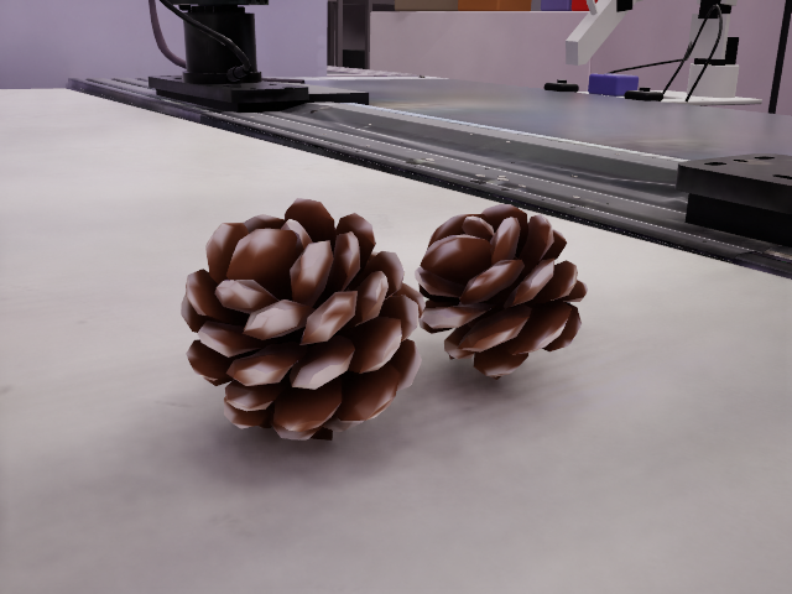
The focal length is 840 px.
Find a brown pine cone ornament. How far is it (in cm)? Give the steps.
Position in the image: (271, 282)
Edge pixels: (239, 222), (362, 421)
Span in pixels = sqrt((362 - 239)**2 + (421 - 222)**2) = 234 px
Real span ~ 3.9 cm
Depth = focal length * real span / span in pixels = 840 * 3.9 / 234 = 14.0 cm
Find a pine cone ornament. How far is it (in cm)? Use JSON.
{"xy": [506, 267], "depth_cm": 16.0}
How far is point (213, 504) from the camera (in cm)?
12.9
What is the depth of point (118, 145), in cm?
50.2
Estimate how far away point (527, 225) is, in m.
0.173
